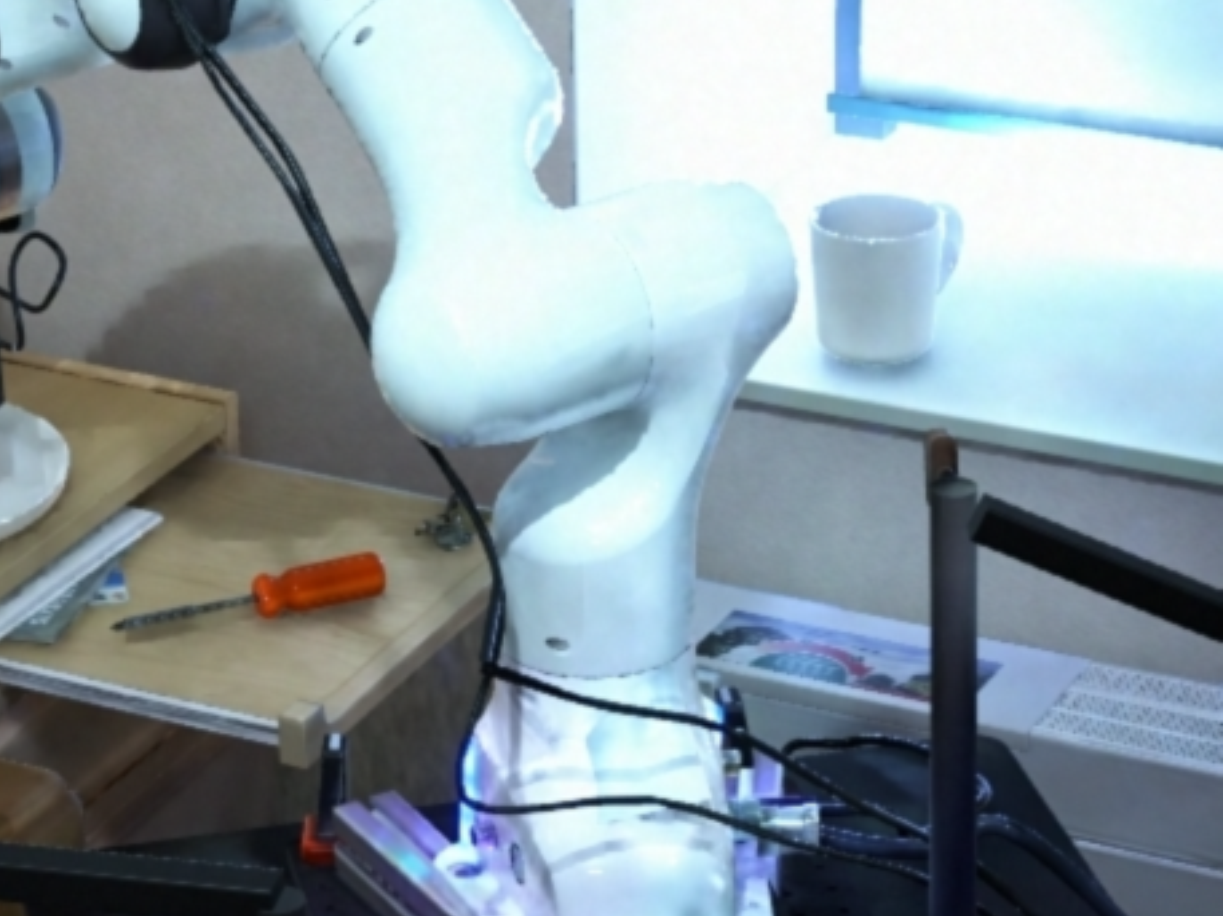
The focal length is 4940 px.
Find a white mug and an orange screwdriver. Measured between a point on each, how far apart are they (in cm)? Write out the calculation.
White mug: pixel (865, 314), depth ≈ 338.4 cm
Orange screwdriver: pixel (311, 582), depth ≈ 326.8 cm
Gap across the image ≈ 42.1 cm
Depth gap = 338.4 - 326.8 = 11.6 cm
Straight-line distance = √(gap across the image² + depth gap²) = √(42.1² + 11.6²) = 43.7 cm
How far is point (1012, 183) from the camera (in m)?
3.725
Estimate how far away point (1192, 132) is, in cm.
363.3
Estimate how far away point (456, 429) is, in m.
2.563
